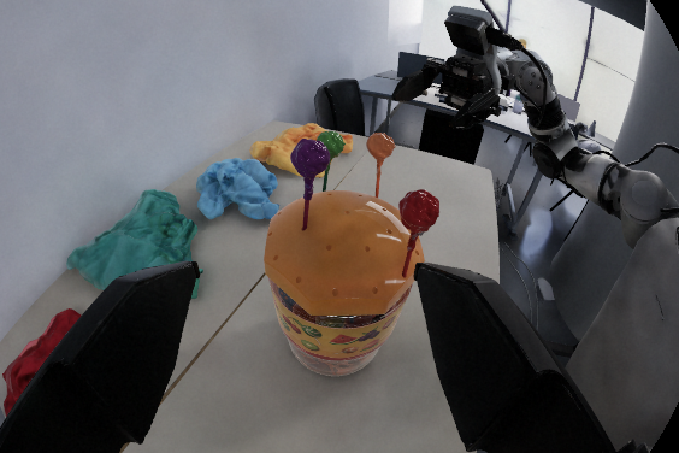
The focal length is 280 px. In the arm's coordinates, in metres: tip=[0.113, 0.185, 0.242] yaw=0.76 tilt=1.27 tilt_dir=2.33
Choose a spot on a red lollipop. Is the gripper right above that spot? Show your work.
Red lollipop: pixel (423, 203)
Going straight down, the gripper lands at: (315, 425)
Offset right in the picture ≈ 0.070 m
Offset up in the picture ≈ 0.081 m
Picture right, in the arm's axes = (cos(yaw), sin(yaw)) = (cos(0.76), sin(0.76)) = (0.725, 0.689)
Picture up, in the arm's axes = (-sin(yaw), cos(yaw)) = (-0.689, 0.725)
Move = offset right × picture right + offset up × picture up = 0.070 × (0.725, 0.689) + 0.081 × (-0.689, 0.725) = (-0.005, 0.107) m
Target = tip + move = (0.113, 0.185) + (-0.005, 0.107) = (0.108, 0.292) m
Distance to move = √((-0.005)² + 0.107²) = 0.107 m
Lined up (within 0.02 m)? 0.107 ≥ 0.02, so no
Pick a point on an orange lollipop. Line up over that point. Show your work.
Orange lollipop: pixel (384, 147)
Going straight down, the gripper lands at: (315, 425)
Offset right in the picture ≈ 0.068 m
Offset up in the picture ≈ 0.181 m
Picture right, in the arm's axes = (cos(yaw), sin(yaw)) = (cos(0.76), sin(0.76)) = (0.725, 0.689)
Picture up, in the arm's axes = (-sin(yaw), cos(yaw)) = (-0.689, 0.725)
Move = offset right × picture right + offset up × picture up = 0.068 × (0.725, 0.689) + 0.181 × (-0.689, 0.725) = (-0.075, 0.178) m
Target = tip + move = (0.113, 0.185) + (-0.075, 0.178) = (0.038, 0.363) m
Distance to move = √((-0.075)² + 0.178²) = 0.193 m
Lined up before the move (within 0.02 m)? 0.193 ≥ 0.02, so no
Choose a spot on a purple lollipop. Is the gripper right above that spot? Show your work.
Purple lollipop: pixel (307, 154)
Going straight down, the gripper lands at: (315, 425)
Offset right in the picture ≈ -0.001 m
Offset up in the picture ≈ 0.112 m
Picture right, in the arm's axes = (cos(yaw), sin(yaw)) = (cos(0.76), sin(0.76)) = (0.725, 0.689)
Picture up, in the arm's axes = (-sin(yaw), cos(yaw)) = (-0.689, 0.725)
Move = offset right × picture right + offset up × picture up = -0.001 × (0.725, 0.689) + 0.112 × (-0.689, 0.725) = (-0.078, 0.081) m
Target = tip + move = (0.113, 0.185) + (-0.078, 0.081) = (0.035, 0.266) m
Distance to move = √((-0.078)² + 0.081²) = 0.112 m
Lined up (within 0.02 m)? 0.112 ≥ 0.02, so no
